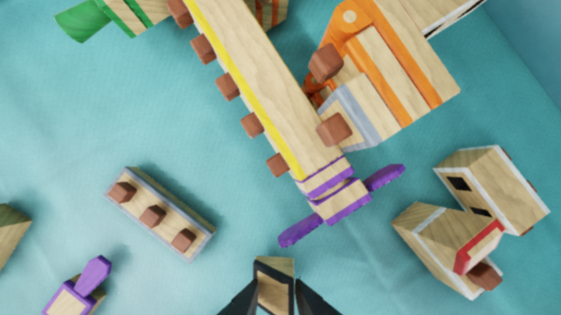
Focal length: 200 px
1. Does the purple-trimmed wooden block @ (68, 306) sit on the left-hand side of the gripper in this picture? Return a boolean.
True
2. Please tell me the depth of the grey-trimmed wooden block @ (164, 221) as seen from the camera. No need to be exact.
17 centimeters
3. The gripper needs to line up with the grey-trimmed wooden block @ (164, 221); what side-to-side move does that take? No need to be exact.
Left by 9 centimeters
